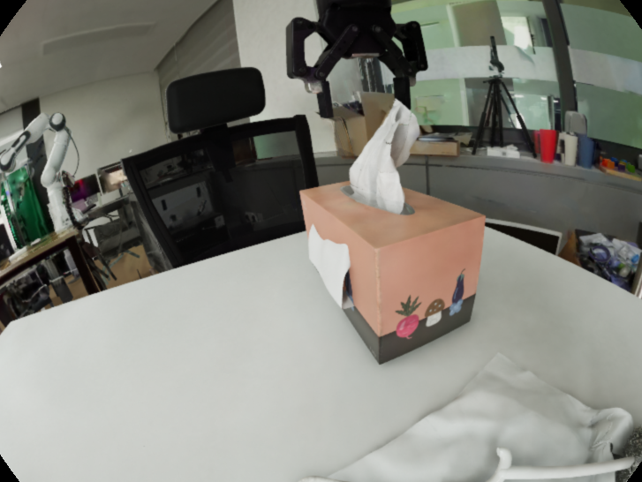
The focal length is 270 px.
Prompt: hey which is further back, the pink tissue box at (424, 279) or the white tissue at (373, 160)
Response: white tissue

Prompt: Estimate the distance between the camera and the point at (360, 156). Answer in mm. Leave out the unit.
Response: 295

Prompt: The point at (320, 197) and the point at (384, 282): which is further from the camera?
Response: point at (320, 197)

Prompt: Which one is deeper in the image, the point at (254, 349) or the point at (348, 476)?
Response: point at (254, 349)

